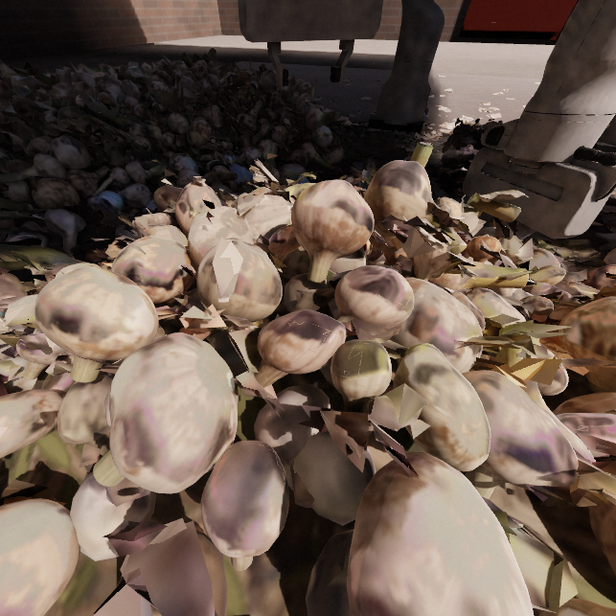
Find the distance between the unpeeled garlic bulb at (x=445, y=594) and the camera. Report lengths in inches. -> approximately 2.2 in
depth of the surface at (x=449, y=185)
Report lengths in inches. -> approximately 22.3 in
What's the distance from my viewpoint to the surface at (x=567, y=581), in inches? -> approximately 3.6 in
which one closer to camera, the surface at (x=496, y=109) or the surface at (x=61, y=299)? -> the surface at (x=61, y=299)
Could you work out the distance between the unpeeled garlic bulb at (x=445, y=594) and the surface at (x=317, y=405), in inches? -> approximately 3.0 in
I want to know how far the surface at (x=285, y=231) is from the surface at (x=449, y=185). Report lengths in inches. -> approximately 20.2 in
